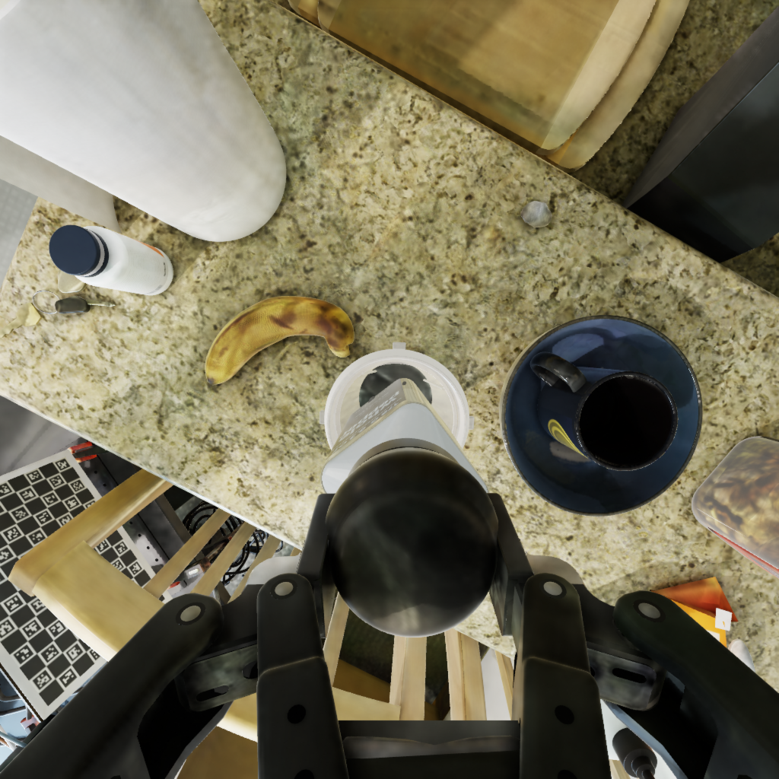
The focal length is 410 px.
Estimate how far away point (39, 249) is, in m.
0.428
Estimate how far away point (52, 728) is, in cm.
6.5
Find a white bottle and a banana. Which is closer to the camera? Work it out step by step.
White bottle: at (131, 263), depth: about 36.0 cm
Banana: at (243, 336), depth: about 40.0 cm
Compare the depths: 36.0 < 40.0
Closer: white bottle
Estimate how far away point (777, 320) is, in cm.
42.7
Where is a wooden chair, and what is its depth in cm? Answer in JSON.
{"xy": [54, 577], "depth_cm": 40.9}
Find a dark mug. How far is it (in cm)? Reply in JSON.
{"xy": [592, 410], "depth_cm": 42.7}
